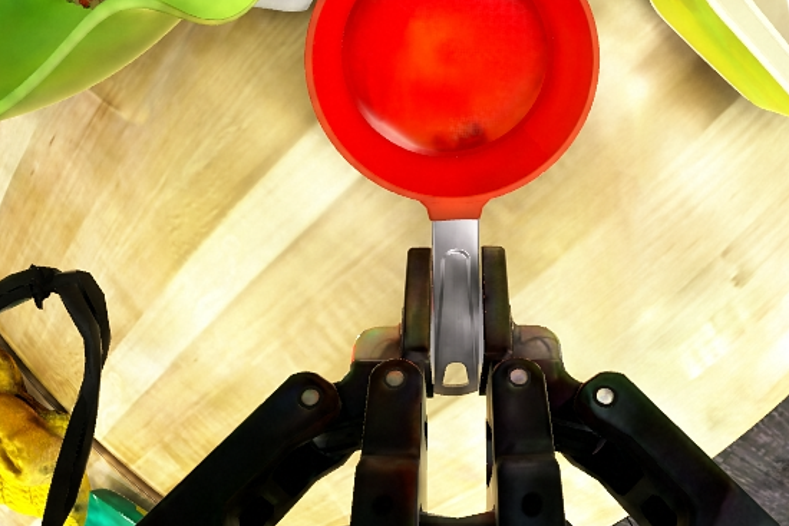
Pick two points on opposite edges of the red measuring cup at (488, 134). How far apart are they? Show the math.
Physical size ≈ 6.1 cm
Opposite edges: (376, 183), (596, 89)
Size in the image = √((596 - 376)² + (183 - 89)²) = 239 px
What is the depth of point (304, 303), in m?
0.19
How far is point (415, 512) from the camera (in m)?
0.07
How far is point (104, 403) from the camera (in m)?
0.20
